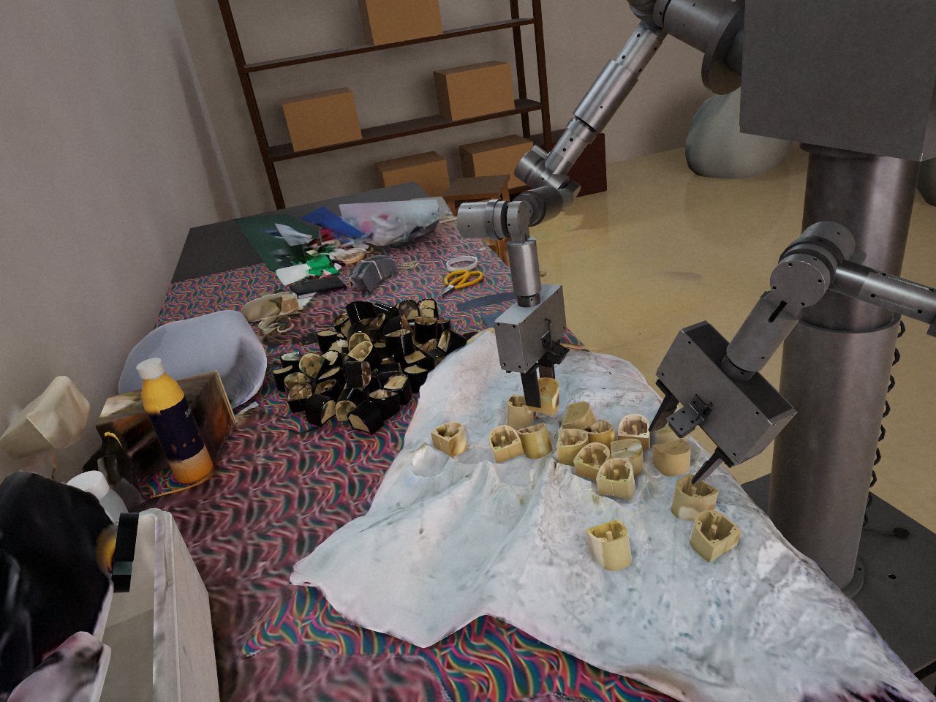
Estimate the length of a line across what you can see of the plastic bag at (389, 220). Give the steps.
Actual size ≈ 13.1 cm
Opposite edges: (388, 201), (391, 244)
Size in the image = √((391 - 388)² + (244 - 201)²) = 43 px
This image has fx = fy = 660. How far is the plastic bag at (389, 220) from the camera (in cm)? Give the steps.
Depth = focal length × actual size / size in the image = 660 × 13.1 / 43 = 201.1 cm
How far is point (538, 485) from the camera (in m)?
0.962
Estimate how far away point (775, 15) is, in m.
0.887
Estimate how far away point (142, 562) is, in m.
0.838
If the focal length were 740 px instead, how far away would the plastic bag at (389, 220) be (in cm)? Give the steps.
Depth = focal length × actual size / size in the image = 740 × 13.1 / 43 = 225.4 cm
